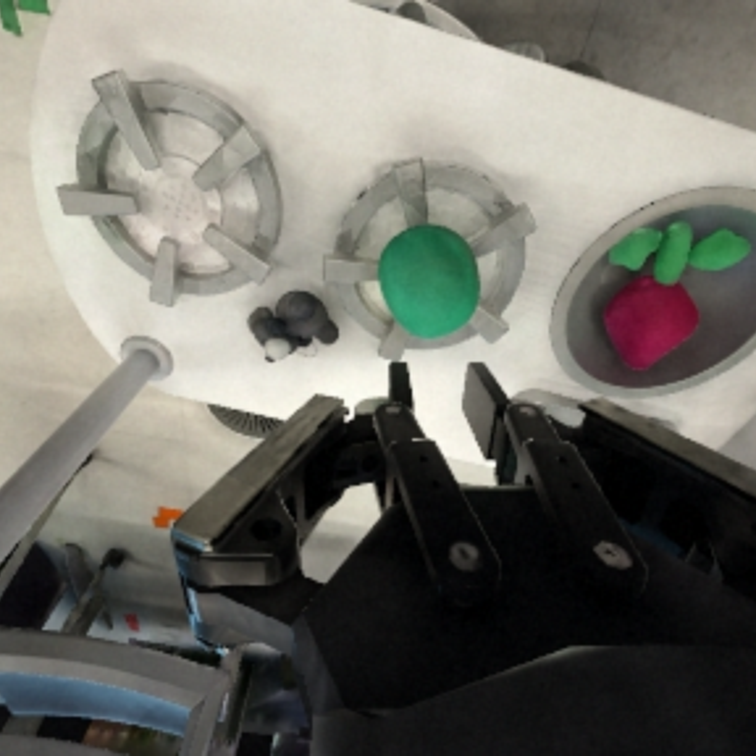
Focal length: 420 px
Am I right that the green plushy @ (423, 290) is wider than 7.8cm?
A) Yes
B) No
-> B
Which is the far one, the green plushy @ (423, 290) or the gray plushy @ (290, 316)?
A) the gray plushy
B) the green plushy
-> A
